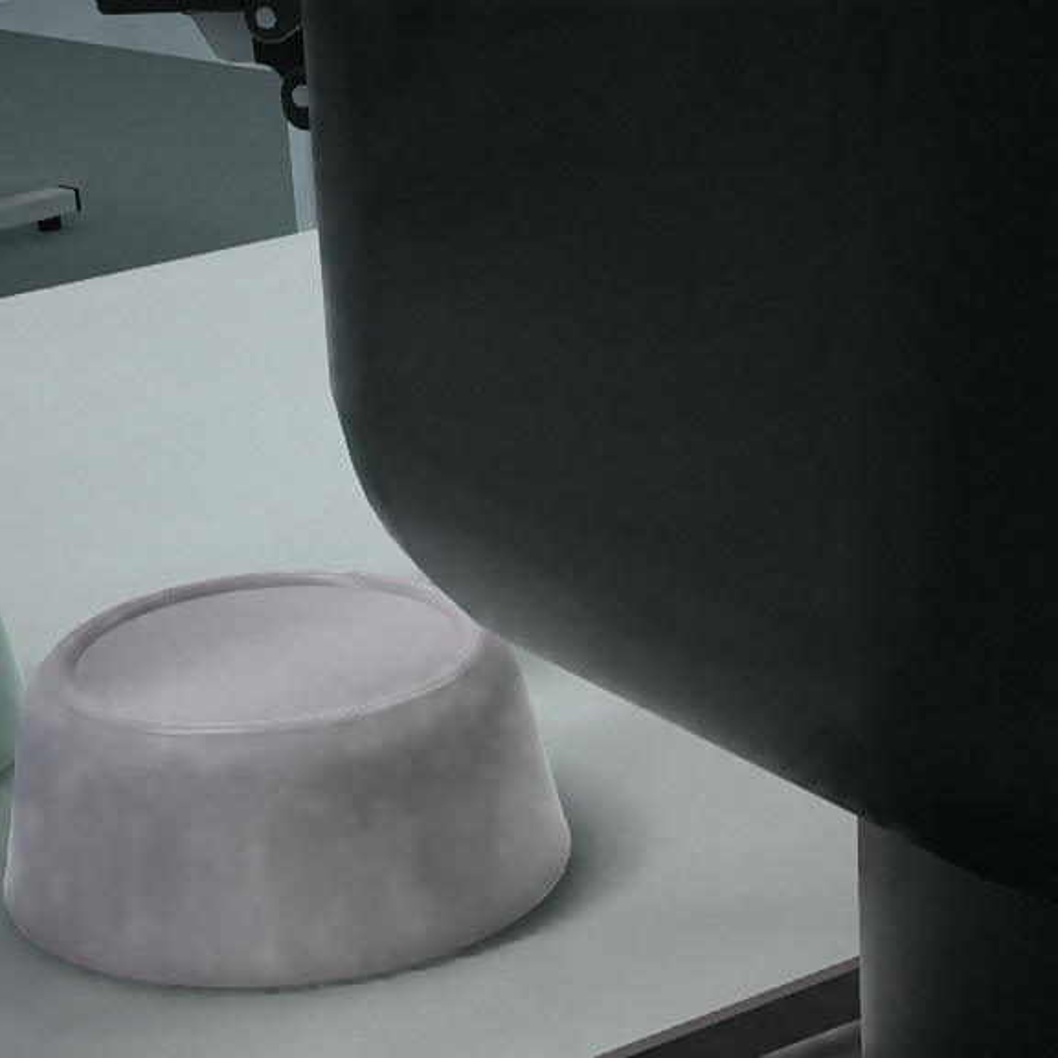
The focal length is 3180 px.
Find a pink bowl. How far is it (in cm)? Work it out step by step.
Position in the image: (278, 796)
Endpoints: (13, 798), (547, 760)
Apparent span = √((547 − 13)² + (798 − 760)²) = 535 px
Physical span ≈ 10.5 cm
Depth = focal length × physical span ÷ apparent span = 3180 × 10.5 ÷ 535 = 62.4 cm
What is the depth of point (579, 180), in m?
0.302
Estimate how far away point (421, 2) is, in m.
0.320
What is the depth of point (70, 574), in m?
0.832
